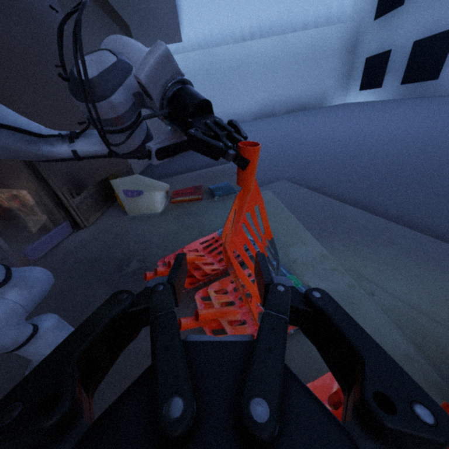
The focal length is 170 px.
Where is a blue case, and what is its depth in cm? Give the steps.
Pixel: (220, 192)
Endpoints: (212, 193), (234, 187)
Apparent size = sqrt((234 - 212)**2 + (193 - 187)**2) = 23 px
Physical size ~ 22.8 cm
Depth = focal length * physical size / apparent size = 170 * 22.8 / 23 = 168.5 cm
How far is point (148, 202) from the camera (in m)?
1.53
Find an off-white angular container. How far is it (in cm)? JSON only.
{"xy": [142, 200], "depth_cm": 155.3}
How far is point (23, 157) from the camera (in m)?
0.34
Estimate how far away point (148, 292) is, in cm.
10.5
